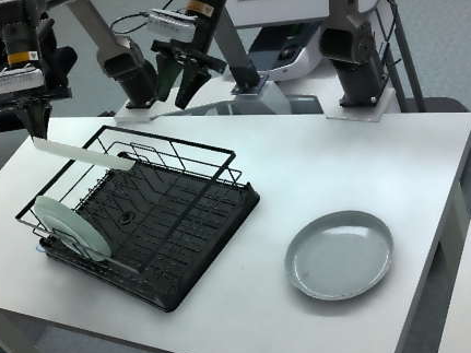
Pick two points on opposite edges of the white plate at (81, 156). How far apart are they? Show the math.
Actual size ≈ 17.2 cm
Opposite edges: (34, 143), (132, 166)
Apparent size = √((132 − 34)² + (166 − 143)²) = 101 px
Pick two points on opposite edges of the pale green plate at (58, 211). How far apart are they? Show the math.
Actual size ≈ 17.1 cm
Opposite edges: (34, 204), (110, 250)
Apparent size = √((110 − 34)² + (250 − 204)²) = 89 px
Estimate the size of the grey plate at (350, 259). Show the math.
Actual size ≈ 18.4 cm
Opposite edges: (289, 280), (389, 230)
Apparent size = √((389 − 289)² + (280 − 230)²) = 112 px
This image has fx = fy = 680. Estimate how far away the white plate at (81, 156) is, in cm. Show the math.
Depth = focal length × actual size / apparent size = 680 × 17.2 / 101 = 115.8 cm
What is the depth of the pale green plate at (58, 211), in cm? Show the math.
Depth = focal length × actual size / apparent size = 680 × 17.1 / 89 = 130.7 cm
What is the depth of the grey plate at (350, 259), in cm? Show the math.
Depth = focal length × actual size / apparent size = 680 × 18.4 / 112 = 111.7 cm
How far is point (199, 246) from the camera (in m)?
1.287
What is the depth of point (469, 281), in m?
1.004
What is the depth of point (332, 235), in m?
1.177
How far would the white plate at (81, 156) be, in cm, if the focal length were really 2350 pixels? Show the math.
Depth = focal length × actual size / apparent size = 2350 × 17.2 / 101 = 400.2 cm
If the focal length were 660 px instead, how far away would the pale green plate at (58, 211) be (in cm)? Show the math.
Depth = focal length × actual size / apparent size = 660 × 17.1 / 89 = 126.8 cm
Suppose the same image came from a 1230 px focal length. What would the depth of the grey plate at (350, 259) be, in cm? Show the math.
Depth = focal length × actual size / apparent size = 1230 × 18.4 / 112 = 202.1 cm
